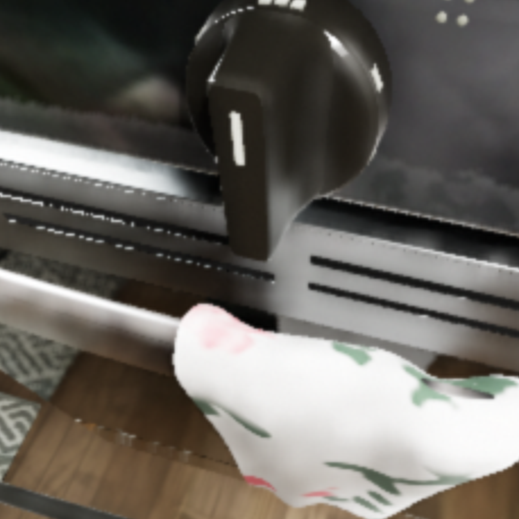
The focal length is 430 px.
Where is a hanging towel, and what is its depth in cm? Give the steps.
Location: (343, 397)
Endpoints: (186, 390), (508, 466)
Apparent span = √((508 − 186)² + (466 − 390)²) = 331 px
Physical span ≈ 11.1 cm
Depth = focal length × physical span / apparent span = 430 × 11.1 / 331 = 14.4 cm
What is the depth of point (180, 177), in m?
0.172
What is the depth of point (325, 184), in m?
0.117
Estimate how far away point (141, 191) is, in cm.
16.9
